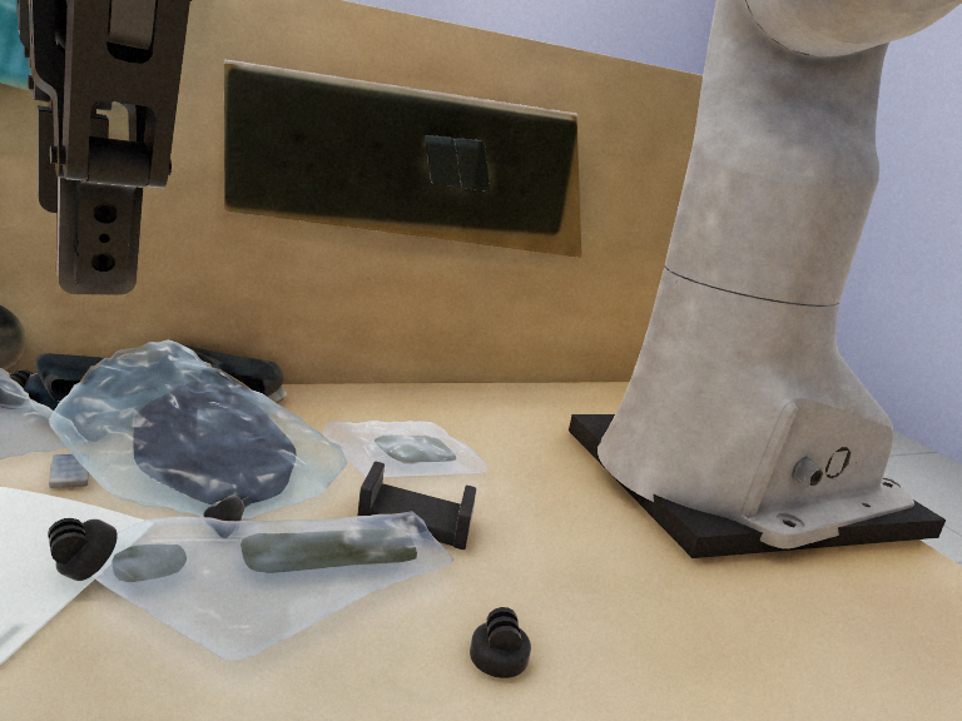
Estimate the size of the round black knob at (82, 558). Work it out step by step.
Real span ≈ 2.6 cm
Endpoints: (82, 522), (82, 580)
Span in the image = 580 - 522 = 58 px
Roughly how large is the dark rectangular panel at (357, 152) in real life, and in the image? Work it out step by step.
Real span ≈ 28.2 cm
Endpoints: (224, 135), (579, 181)
Span in the image = √((579 - 224)² + (181 - 135)²) = 358 px
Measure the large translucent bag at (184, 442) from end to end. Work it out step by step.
Real span ≈ 14.7 cm
Endpoints: (82, 379), (287, 505)
Span in the image = √((287 - 82)² + (505 - 379)²) = 241 px
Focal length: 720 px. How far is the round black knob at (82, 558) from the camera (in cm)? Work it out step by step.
Distance = focal length · real span / span in the image = 720 · 2.6 / 58 = 32.3 cm
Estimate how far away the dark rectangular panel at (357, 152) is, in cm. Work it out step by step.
Distance = focal length · real span / span in the image = 720 · 28.2 / 358 = 56.7 cm
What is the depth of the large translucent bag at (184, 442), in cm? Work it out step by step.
Distance = focal length · real span / span in the image = 720 · 14.7 / 241 = 43.9 cm
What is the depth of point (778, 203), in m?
0.401
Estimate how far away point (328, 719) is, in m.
0.277
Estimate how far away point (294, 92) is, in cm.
50.0
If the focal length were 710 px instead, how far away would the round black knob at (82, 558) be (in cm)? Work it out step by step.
Distance = focal length · real span / span in the image = 710 · 2.6 / 58 = 31.8 cm
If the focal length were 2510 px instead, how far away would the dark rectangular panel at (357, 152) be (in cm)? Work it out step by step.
Distance = focal length · real span / span in the image = 2510 · 28.2 / 358 = 197.7 cm
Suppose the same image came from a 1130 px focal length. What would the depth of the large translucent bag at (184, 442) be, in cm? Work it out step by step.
Distance = focal length · real span / span in the image = 1130 · 14.7 / 241 = 68.9 cm
